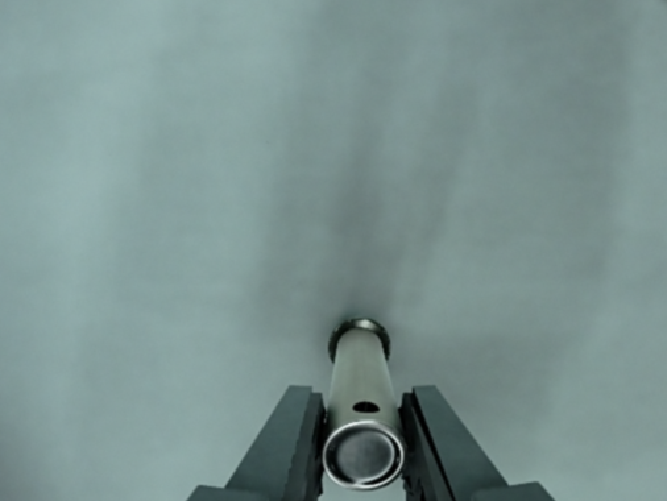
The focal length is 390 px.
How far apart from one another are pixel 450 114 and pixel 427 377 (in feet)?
0.274

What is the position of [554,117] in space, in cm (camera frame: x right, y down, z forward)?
(7.4, -4.5, 11.1)

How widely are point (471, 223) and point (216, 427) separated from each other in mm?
108

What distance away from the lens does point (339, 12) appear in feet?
0.373

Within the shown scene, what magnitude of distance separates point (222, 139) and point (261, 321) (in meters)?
0.059

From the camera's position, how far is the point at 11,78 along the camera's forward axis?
0.122m

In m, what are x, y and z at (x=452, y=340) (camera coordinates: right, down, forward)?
(0.037, 0.028, 0.115)

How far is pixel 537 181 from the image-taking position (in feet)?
0.368

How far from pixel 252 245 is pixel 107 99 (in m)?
0.080

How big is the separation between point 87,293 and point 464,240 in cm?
13.1

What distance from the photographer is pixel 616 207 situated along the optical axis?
11.1 cm

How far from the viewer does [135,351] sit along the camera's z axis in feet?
0.398

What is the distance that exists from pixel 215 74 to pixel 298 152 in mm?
41

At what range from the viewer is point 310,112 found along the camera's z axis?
0.115m

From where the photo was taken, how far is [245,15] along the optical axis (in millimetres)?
115

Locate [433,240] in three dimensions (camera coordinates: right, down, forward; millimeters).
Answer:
(30, -3, 115)

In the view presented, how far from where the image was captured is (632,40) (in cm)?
10.7

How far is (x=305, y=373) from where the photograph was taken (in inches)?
4.65
